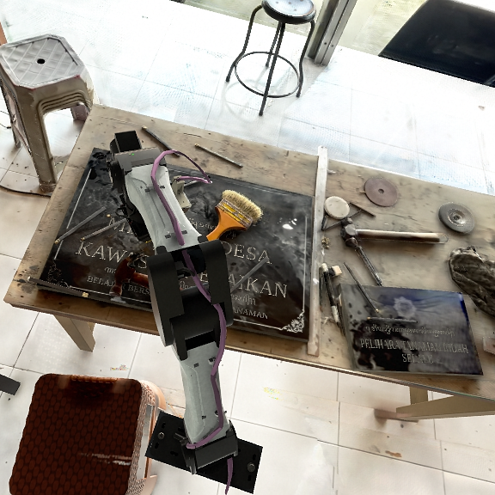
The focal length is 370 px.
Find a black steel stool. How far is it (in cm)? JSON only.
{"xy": [302, 15], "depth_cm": 176.1}
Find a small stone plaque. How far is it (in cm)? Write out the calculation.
Location: (453, 348)
Opposite edges: (408, 372), (412, 288)
Size in the image = √((412 - 408)² + (372 - 288)²) = 84 px
Actual size ≈ 20.9 cm
Distance from the camera = focal length · actual size / size in the image = 370 · 20.9 / 84 = 92.1 cm
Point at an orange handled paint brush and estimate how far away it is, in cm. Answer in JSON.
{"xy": [237, 214], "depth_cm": 93.2}
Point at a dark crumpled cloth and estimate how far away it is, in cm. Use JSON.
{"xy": [492, 276], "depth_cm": 96.9}
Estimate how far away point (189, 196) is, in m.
0.957
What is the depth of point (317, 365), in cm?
86.1
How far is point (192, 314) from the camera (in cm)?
45.2
